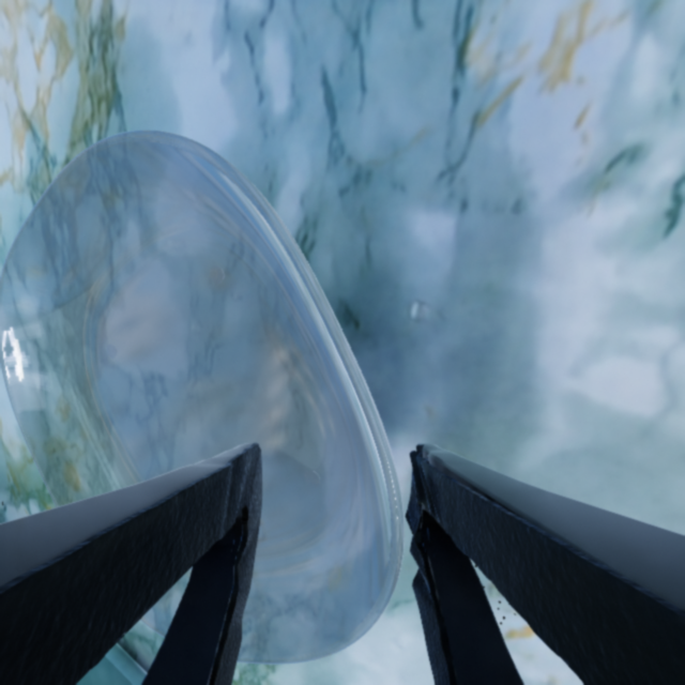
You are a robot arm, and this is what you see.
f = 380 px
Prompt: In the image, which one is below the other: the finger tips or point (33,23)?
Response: the finger tips

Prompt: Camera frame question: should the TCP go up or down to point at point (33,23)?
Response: up

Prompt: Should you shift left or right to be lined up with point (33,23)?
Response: left

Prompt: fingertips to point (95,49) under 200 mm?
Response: yes

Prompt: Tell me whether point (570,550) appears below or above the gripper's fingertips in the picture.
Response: below

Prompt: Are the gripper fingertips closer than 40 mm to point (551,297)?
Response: no

